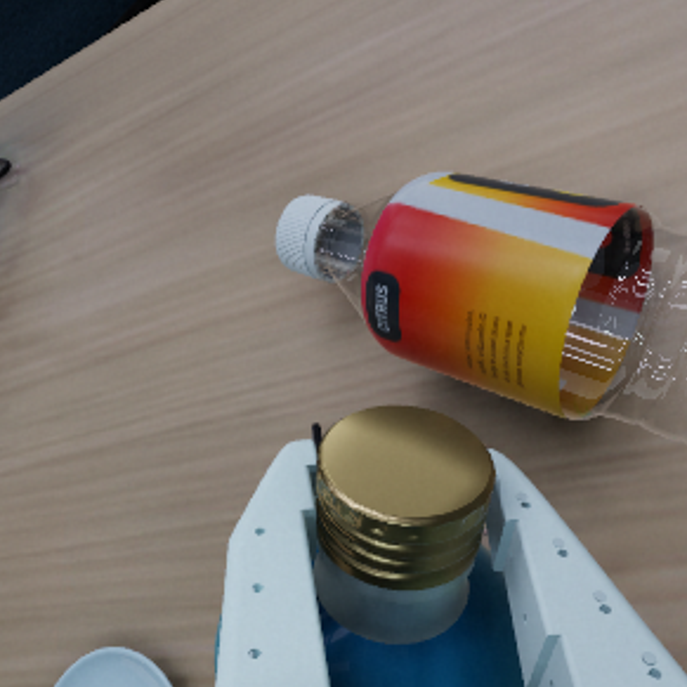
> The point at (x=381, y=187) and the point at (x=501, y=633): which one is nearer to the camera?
point at (x=501, y=633)
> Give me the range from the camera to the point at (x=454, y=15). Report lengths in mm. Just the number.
331
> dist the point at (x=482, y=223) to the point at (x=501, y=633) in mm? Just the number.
125
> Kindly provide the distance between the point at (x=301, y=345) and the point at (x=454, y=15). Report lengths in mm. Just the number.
166
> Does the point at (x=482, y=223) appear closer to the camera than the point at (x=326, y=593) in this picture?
Nope.
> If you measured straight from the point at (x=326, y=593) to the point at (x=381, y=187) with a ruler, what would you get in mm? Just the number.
230
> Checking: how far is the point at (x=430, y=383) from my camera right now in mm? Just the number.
281
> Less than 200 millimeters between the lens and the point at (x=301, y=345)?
Nope.
